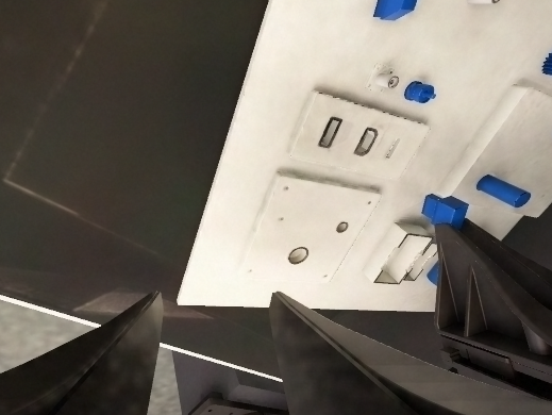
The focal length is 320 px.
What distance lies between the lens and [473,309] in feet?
0.81

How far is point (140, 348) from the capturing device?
0.243 ft

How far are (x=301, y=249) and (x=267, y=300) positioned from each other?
7.3cm

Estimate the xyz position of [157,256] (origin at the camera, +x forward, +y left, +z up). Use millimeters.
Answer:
(276, 115, -48)

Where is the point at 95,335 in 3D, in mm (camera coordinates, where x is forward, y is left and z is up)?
(57, 38, -27)

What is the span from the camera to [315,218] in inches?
12.22

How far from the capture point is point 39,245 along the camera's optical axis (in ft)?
0.73

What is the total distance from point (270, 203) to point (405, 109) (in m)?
0.13

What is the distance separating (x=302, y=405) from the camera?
8.2cm

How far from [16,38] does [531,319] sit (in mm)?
331

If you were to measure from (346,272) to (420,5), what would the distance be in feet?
0.81

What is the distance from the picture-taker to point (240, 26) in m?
0.22

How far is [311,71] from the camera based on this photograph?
248 millimetres

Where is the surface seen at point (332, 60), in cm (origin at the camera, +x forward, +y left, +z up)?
(25.1, -3.1, 10.2)

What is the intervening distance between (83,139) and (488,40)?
31.5cm

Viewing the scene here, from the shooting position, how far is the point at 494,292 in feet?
0.79

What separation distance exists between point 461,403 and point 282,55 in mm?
230

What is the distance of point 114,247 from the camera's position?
0.25 metres
